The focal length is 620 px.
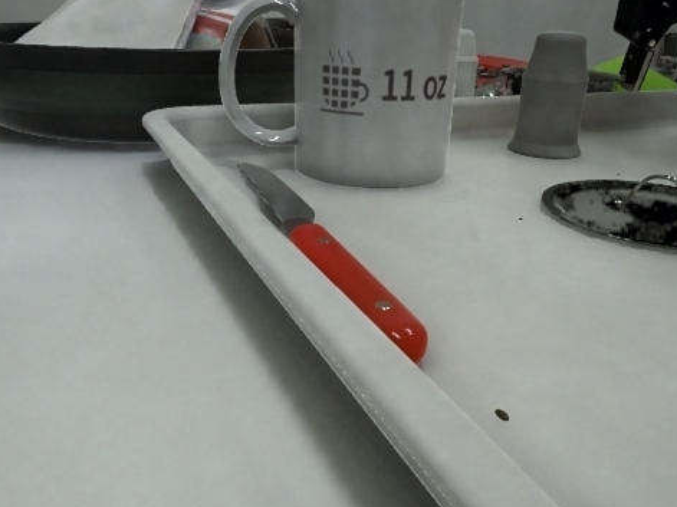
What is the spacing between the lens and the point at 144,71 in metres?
0.354

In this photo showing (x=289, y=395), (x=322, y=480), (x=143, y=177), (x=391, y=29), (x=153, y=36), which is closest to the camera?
(x=322, y=480)

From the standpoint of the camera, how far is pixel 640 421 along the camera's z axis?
0.138 m

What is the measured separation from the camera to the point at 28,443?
5.29 inches

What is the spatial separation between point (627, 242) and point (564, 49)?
0.160 m

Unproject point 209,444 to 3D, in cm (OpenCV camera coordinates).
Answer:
(-2.8, 4.2, 13.5)

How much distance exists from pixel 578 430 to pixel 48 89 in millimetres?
343

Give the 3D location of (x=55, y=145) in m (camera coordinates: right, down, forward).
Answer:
(-0.175, -0.066, 0.390)

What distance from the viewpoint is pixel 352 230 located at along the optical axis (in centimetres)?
24.8

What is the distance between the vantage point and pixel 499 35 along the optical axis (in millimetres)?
1206

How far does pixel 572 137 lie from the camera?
0.376m

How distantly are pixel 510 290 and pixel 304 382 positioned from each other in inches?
3.14

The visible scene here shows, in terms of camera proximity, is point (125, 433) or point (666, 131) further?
point (666, 131)

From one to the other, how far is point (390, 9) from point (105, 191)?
0.159m

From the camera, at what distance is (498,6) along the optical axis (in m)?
1.178

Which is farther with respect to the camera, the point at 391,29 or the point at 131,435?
the point at 391,29

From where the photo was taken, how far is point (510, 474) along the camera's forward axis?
3.39 inches
